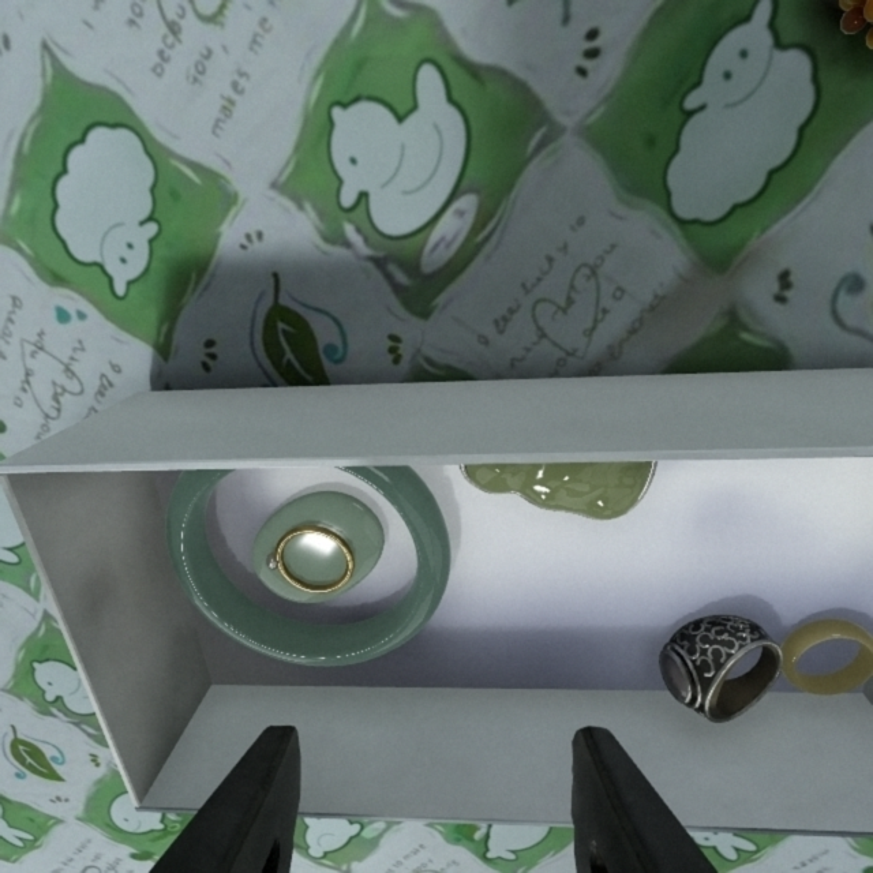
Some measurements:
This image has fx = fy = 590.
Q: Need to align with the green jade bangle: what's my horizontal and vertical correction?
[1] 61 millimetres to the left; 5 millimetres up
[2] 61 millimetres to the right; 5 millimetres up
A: 1
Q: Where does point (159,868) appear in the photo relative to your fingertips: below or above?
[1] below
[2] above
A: 1
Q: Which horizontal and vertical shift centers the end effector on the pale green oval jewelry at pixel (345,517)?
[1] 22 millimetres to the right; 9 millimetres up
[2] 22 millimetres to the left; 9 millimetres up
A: 2
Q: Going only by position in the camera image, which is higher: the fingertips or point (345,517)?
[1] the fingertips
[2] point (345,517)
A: 2
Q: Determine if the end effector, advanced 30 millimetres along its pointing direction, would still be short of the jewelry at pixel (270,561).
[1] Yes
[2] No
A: 1
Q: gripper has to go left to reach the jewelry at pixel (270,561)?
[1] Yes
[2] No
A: 1
